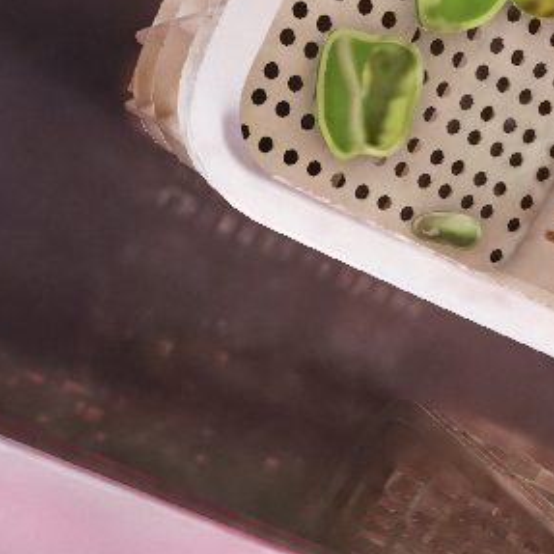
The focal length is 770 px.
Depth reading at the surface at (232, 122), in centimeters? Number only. 25.5
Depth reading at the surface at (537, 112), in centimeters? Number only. 60.1
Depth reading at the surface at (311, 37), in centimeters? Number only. 53.6
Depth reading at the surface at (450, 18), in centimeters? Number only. 55.3
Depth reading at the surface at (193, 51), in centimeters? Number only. 27.6
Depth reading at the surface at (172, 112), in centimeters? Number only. 35.5
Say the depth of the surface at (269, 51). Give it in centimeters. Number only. 53.0
